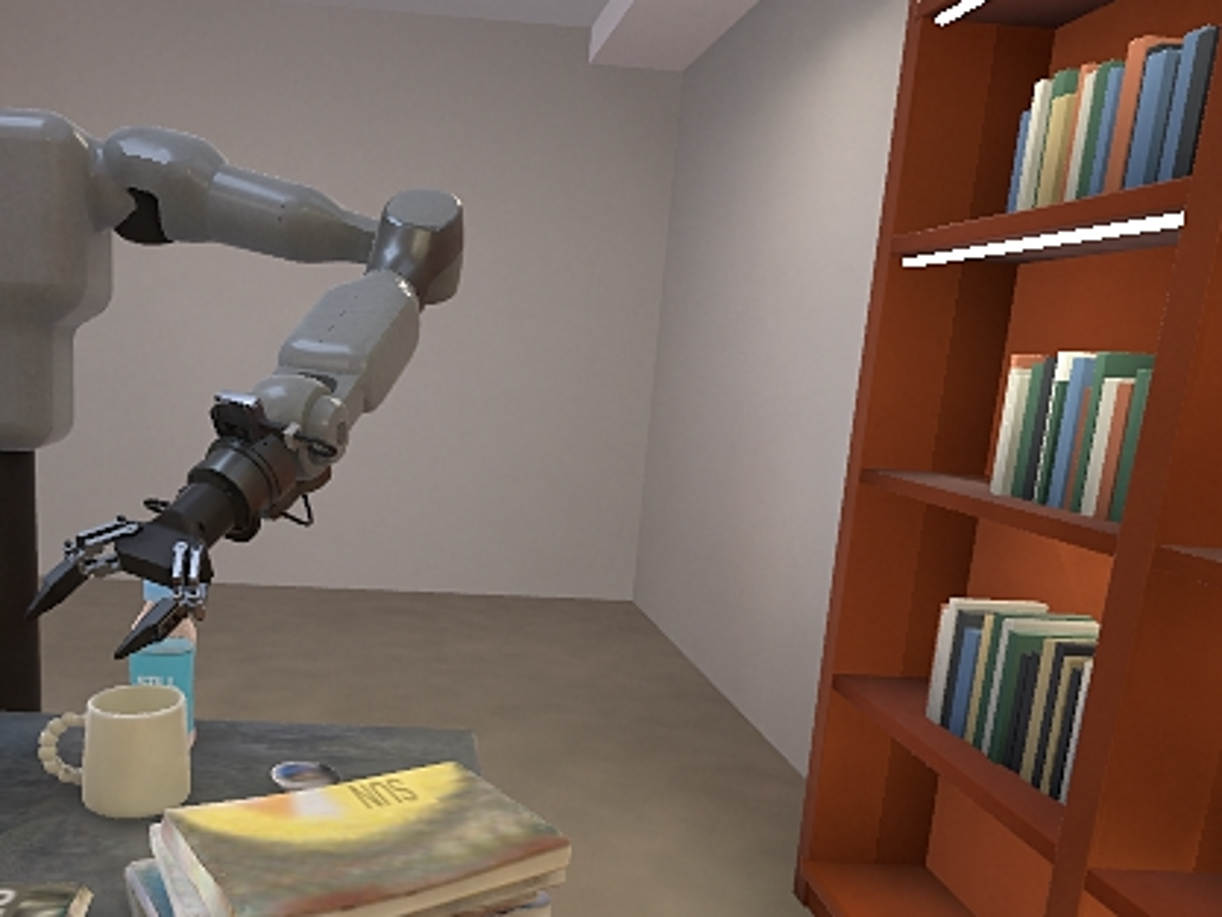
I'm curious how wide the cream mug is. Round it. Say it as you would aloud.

Thirteen centimetres.

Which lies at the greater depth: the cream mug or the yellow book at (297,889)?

The cream mug.

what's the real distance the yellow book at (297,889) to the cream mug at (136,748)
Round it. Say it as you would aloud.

Thirty-five centimetres.

